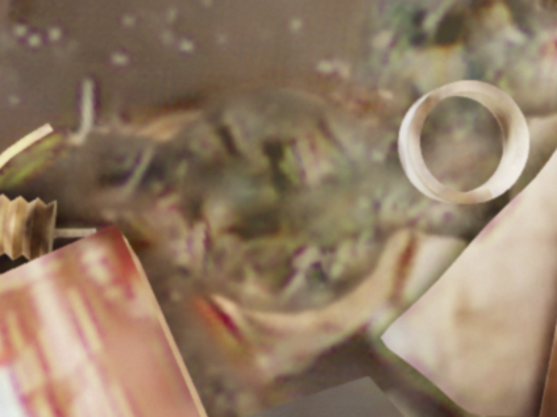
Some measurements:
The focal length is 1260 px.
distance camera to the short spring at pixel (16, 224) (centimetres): 27.8
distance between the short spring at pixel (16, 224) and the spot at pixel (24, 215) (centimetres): 0.3
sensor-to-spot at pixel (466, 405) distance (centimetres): 28.2
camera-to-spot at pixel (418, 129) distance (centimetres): 29.0
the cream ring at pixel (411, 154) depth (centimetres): 29.0
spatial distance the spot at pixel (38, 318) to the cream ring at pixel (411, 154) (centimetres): 9.2
